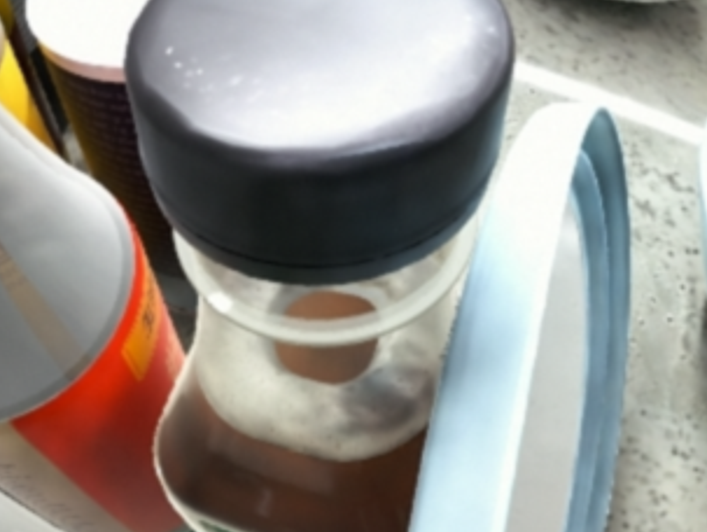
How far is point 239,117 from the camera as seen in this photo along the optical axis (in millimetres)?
60

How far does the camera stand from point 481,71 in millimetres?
63

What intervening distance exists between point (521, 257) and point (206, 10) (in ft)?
0.169

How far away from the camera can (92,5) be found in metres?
0.191

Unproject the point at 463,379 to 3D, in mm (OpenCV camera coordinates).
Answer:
(13, 14, 88)

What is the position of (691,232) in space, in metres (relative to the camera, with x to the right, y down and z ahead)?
(0.160, -0.015, 0.320)

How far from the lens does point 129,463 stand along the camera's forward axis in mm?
173

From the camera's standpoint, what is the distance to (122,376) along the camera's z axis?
0.149 meters

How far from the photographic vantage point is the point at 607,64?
382 millimetres

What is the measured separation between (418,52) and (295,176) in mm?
17

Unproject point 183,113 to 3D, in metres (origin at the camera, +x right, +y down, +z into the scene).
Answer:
(-0.015, -0.013, 0.060)

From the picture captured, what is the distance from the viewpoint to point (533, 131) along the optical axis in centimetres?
11.9

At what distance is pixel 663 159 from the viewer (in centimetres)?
34.4

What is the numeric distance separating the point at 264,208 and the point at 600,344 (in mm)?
193

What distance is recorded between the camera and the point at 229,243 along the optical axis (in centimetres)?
6.8
